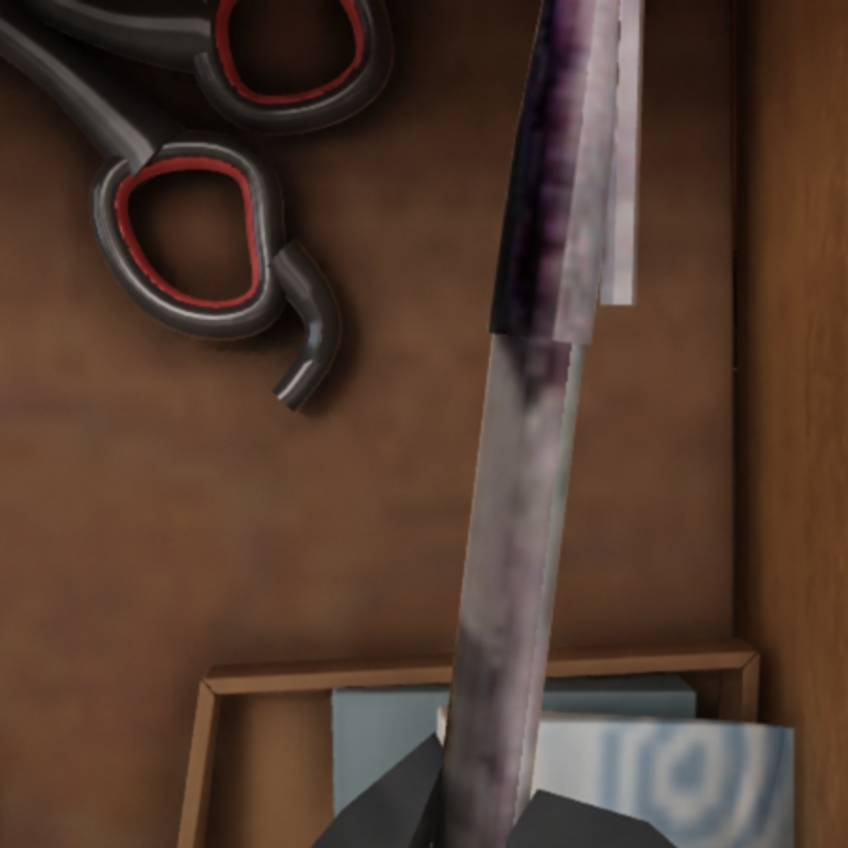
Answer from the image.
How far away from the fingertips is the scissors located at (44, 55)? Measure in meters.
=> 0.161 m
